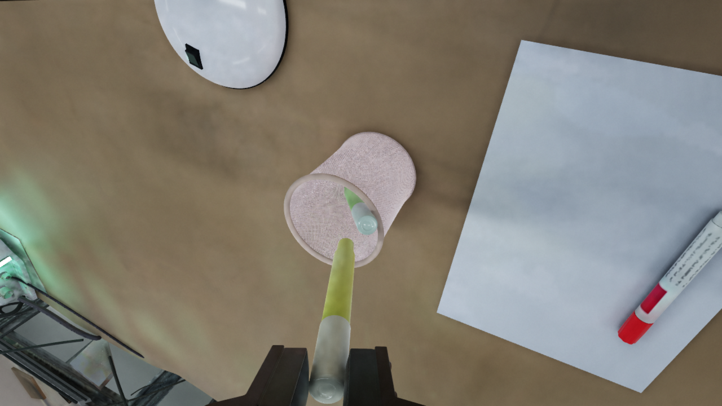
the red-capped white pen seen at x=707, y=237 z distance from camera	0.283 metres
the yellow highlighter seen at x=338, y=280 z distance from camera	0.219 metres
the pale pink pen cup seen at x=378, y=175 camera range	0.316 metres
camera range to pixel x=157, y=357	0.867 metres
